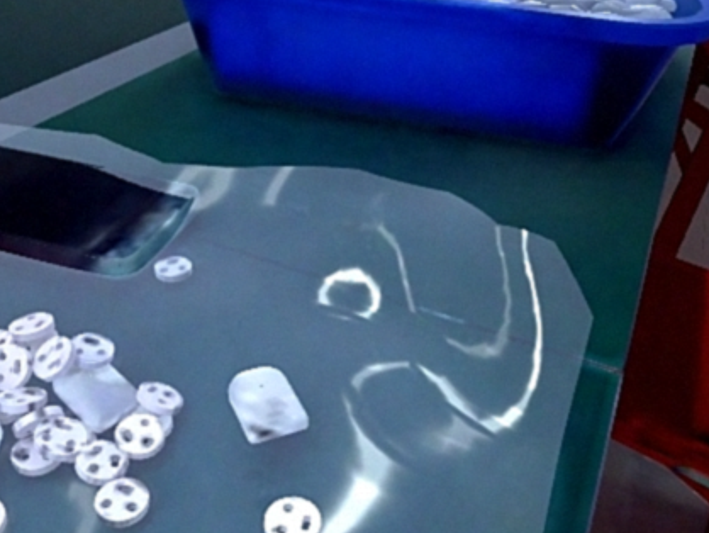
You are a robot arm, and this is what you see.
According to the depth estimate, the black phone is 38.0 cm from the camera.
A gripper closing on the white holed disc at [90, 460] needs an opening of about 1.6 cm.
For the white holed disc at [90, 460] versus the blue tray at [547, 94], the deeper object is the blue tray.
